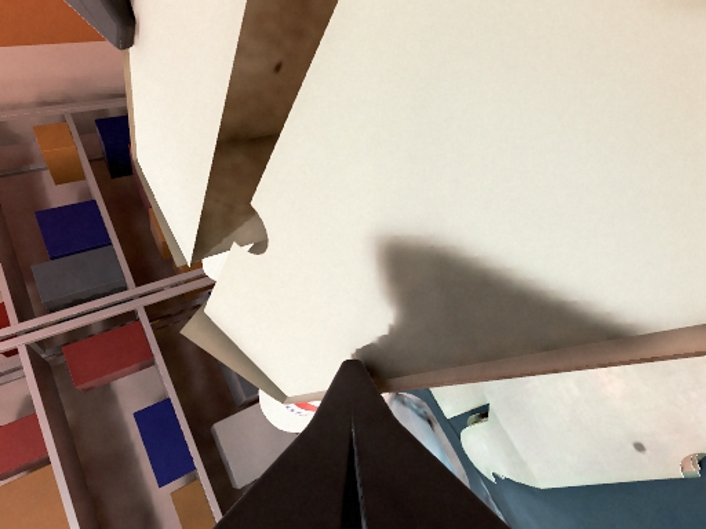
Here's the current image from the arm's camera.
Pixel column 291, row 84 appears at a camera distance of 191 mm.
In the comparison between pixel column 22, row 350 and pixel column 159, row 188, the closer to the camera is pixel column 159, row 188.
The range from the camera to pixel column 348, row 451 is 67 mm.
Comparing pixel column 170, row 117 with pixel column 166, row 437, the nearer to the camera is pixel column 170, row 117.
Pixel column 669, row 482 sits 191 mm from the camera.
